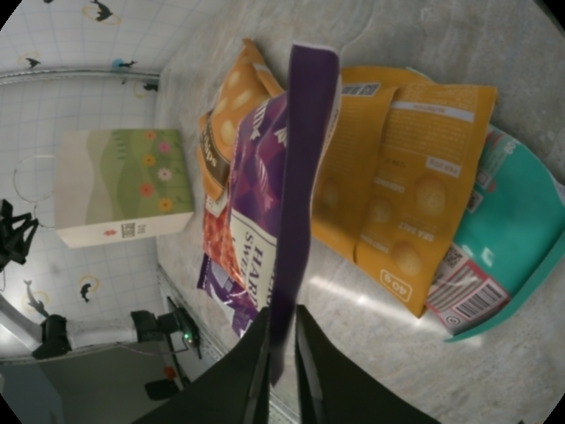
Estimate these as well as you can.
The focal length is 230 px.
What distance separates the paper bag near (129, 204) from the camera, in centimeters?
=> 34.4 cm
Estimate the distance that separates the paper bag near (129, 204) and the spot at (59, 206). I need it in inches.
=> 5.3 in
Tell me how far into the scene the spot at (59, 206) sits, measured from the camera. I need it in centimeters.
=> 25.6 cm
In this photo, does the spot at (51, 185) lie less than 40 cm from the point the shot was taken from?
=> No
